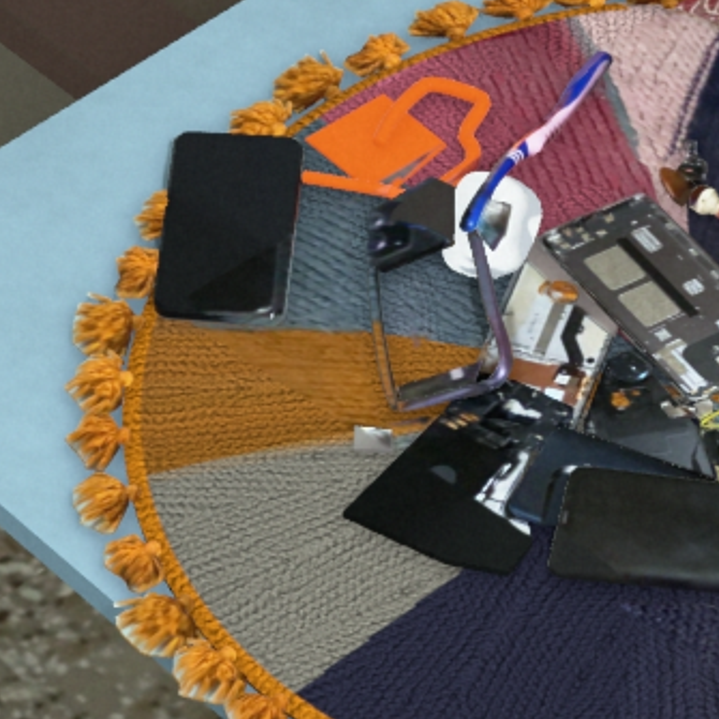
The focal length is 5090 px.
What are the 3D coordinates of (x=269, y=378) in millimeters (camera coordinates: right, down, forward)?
(-49, 11, 2777)

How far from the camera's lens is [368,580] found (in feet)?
8.758

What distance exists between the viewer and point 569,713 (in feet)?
8.527

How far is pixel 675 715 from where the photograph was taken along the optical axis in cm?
259.5

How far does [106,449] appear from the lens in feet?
8.996

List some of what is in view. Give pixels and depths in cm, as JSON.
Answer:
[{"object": "black phone", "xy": [209, 269], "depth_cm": 282.7}, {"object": "flat black panel", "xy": [428, 499], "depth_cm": 270.1}]

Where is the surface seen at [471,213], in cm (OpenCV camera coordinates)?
(6.2, -8.1, 281.3)

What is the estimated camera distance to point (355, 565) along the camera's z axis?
8.784 feet

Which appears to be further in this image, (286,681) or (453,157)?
(453,157)

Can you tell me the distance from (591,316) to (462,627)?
0.232 m

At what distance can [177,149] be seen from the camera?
2.898 meters

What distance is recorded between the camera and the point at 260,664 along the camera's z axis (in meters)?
2.632

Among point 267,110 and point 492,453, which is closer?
point 492,453

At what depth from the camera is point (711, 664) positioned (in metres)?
2.618

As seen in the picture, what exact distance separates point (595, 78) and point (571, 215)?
0.104 m

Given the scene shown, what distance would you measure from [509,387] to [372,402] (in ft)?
0.247

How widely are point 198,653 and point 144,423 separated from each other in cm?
17.3
